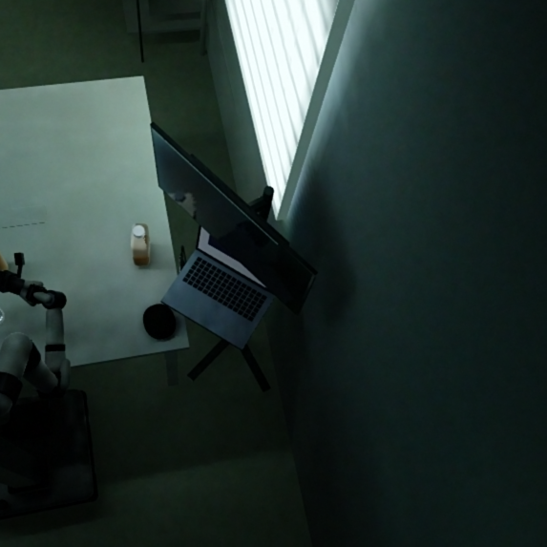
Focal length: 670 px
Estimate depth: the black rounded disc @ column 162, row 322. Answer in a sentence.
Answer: From the viewpoint of this photo, the black rounded disc @ column 162, row 322 is 2.44 meters away.
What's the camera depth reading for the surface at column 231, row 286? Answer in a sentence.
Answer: The surface at column 231, row 286 is at a depth of 2.41 meters.
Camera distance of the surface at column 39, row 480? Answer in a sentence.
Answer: The surface at column 39, row 480 sits 2.64 meters from the camera.
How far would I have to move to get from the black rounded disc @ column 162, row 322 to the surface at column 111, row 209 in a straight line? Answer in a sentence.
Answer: A straight line from the black rounded disc @ column 162, row 322 to the surface at column 111, row 209 would be 0.52 meters long.
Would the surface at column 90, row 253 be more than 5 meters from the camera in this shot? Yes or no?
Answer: No
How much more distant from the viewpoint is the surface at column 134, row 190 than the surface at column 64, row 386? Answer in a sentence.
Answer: The extra depth of the surface at column 134, row 190 over the surface at column 64, row 386 is 0.53 meters.
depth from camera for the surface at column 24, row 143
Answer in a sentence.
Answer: The camera is separated from the surface at column 24, row 143 by 2.68 meters.
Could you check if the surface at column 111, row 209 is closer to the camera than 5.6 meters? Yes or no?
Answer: Yes
